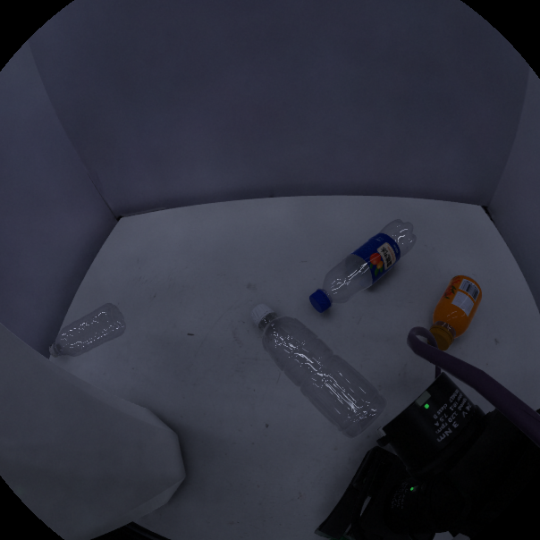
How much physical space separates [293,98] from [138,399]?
60.7 cm

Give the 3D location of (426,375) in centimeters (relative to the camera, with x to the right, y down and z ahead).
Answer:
(22.3, 14.9, 25.0)

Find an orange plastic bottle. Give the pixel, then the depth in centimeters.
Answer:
(452,319), 24.0 centimeters

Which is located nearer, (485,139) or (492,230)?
(485,139)

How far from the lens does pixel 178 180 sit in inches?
21.44

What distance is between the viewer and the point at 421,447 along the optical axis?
0.08 meters

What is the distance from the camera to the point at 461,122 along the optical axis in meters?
0.31

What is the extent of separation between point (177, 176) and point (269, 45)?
390 millimetres

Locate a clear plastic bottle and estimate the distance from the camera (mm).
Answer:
(336, 375), 221 mm

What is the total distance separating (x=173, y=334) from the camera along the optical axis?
0.35 m

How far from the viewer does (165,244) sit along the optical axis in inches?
19.72

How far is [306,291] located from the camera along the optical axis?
37.1cm

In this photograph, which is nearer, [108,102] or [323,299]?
[323,299]

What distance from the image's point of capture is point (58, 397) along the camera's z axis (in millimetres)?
97

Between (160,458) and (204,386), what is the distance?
0.13m

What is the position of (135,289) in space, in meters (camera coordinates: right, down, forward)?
(-0.284, 0.040, 0.429)

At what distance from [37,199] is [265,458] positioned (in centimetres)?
72.8

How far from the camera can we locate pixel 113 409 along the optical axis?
0.517 ft

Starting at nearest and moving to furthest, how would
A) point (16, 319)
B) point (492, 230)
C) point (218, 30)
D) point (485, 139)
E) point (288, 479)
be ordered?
point (288, 479), point (218, 30), point (16, 319), point (485, 139), point (492, 230)
